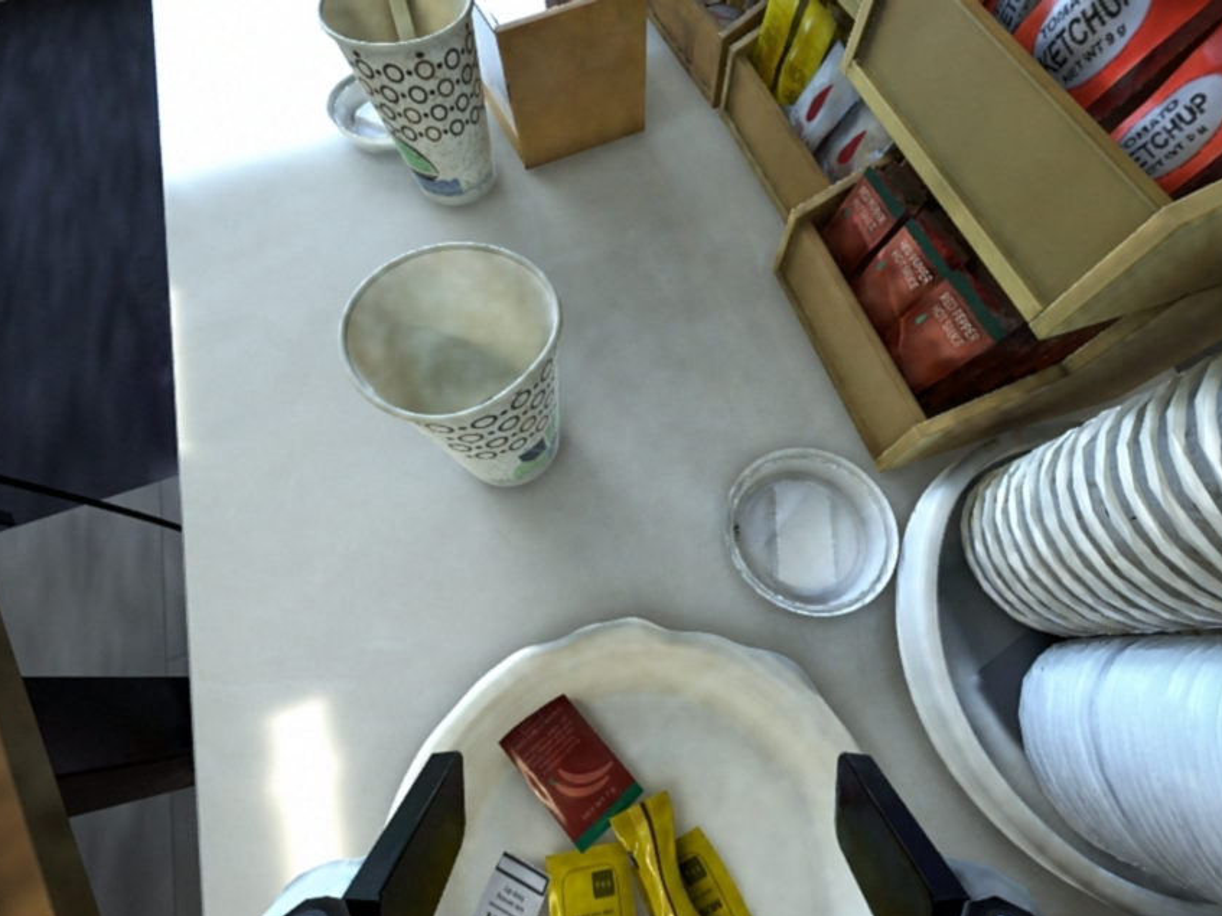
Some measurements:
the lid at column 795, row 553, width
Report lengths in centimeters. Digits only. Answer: 9.1
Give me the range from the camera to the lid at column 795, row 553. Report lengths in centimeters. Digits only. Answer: 27.8
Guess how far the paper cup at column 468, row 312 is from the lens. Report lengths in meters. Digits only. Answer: 0.253
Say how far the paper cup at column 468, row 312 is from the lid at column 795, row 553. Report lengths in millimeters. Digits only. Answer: 213
